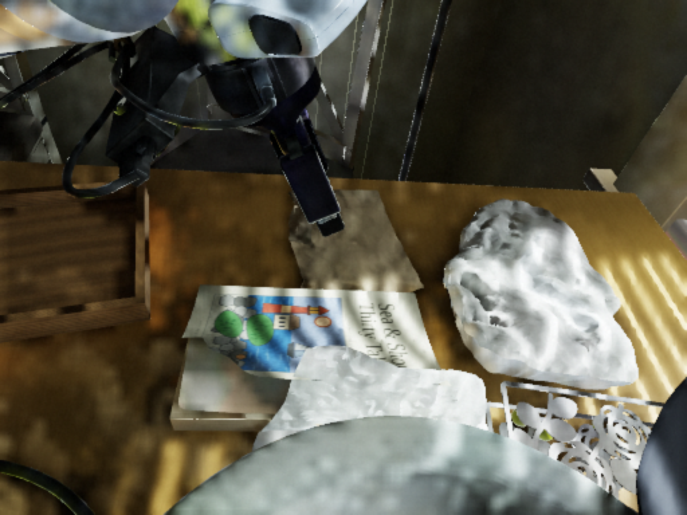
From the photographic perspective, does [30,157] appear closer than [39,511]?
No

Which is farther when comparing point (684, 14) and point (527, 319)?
point (684, 14)

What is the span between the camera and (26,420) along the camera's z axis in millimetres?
342

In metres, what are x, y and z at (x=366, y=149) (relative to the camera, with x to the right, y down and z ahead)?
(0.071, -0.324, 1.399)

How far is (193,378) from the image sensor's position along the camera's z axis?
0.35m

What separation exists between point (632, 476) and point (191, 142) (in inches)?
37.52

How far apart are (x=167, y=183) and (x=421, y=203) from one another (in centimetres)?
30.2

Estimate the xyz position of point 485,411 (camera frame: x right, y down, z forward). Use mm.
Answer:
(113, 123, 373)

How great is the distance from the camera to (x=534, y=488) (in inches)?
7.81

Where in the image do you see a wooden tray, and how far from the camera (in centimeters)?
[36, 325], 37.8 centimeters

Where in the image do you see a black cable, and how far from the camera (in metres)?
[50,484], 0.308 metres

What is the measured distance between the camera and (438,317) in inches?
17.76

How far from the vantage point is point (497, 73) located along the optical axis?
113.0cm

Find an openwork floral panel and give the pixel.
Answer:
[616,471]

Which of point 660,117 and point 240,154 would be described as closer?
point 660,117

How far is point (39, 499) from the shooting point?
308 millimetres

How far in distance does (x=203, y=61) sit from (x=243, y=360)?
0.667ft

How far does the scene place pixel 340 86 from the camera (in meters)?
1.25

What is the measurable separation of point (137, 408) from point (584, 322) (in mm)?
368

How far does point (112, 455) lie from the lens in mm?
332
